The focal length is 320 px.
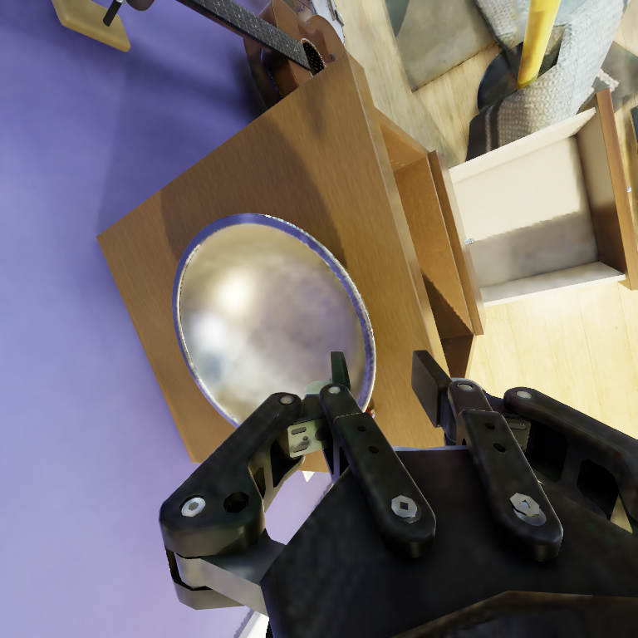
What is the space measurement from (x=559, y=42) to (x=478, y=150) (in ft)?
1.333

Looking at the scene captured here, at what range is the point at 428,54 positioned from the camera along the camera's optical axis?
1.402 m

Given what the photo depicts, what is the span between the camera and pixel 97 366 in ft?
1.420

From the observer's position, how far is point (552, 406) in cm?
10.8

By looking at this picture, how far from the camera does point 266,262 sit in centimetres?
30.6

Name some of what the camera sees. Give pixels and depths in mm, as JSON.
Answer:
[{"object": "guitar hanger", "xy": [89, 24], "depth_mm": 495}, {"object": "drawer", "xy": [445, 204], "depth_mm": 581}]

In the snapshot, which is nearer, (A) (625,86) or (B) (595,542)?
(B) (595,542)

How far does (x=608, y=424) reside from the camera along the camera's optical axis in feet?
4.913

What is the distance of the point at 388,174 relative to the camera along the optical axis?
10.24 inches

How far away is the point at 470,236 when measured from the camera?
86.9cm

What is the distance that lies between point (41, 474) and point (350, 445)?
453 millimetres

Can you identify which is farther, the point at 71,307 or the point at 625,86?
the point at 625,86

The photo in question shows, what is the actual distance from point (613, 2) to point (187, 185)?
1.550 m

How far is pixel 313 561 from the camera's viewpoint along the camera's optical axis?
64 mm

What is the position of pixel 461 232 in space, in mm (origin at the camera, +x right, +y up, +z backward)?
(283, 173, -635)

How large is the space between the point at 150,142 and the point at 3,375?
1.439 ft

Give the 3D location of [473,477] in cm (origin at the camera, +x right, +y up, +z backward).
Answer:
(4.0, -4.1, -8.3)

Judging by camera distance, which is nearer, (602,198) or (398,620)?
(398,620)
